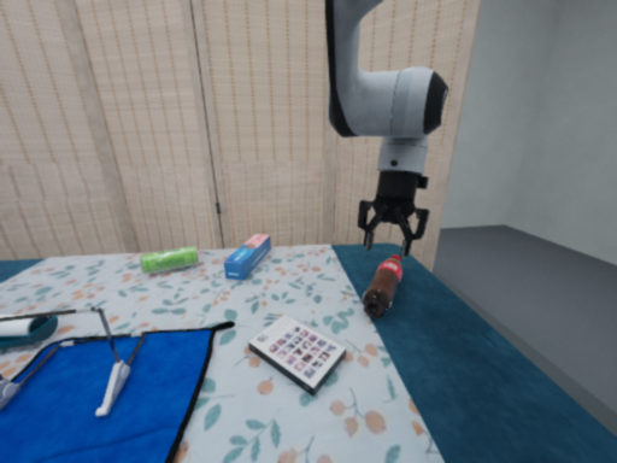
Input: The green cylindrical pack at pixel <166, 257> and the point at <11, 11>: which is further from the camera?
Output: The point at <11, 11>
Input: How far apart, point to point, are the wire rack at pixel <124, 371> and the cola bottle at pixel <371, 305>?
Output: 433 millimetres
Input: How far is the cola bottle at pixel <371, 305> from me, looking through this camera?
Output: 517 millimetres
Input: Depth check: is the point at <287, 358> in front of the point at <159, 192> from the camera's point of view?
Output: Yes
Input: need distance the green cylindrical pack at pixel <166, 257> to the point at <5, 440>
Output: 425 millimetres
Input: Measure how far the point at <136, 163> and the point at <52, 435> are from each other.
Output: 959 millimetres
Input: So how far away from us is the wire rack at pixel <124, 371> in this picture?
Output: 377 millimetres
